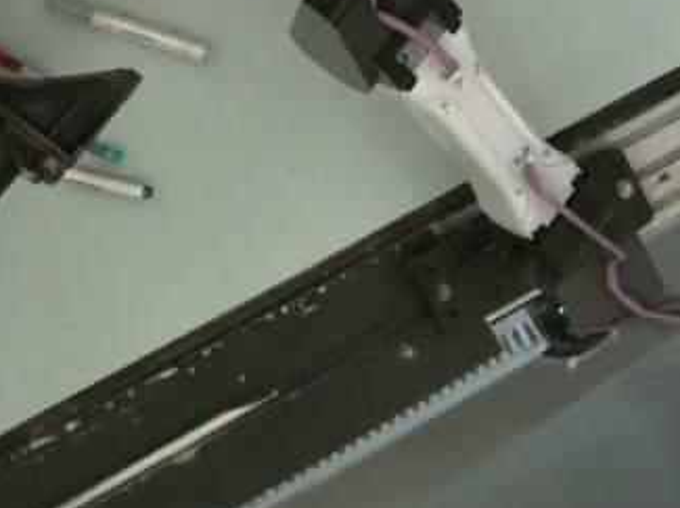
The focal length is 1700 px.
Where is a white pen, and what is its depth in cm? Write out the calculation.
Pixel: (174, 42)
Opposite edges: (92, 15), (210, 55)
Size in pixels = √((210 − 92)² + (55 − 15)²) = 125 px
Actual size ≈ 9.3 cm
Distance from the camera = focal length × actual size / size in pixels = 1700 × 9.3 / 125 = 126.5 cm
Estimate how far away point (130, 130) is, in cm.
130.2
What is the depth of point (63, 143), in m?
1.133
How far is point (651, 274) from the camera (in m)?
1.406
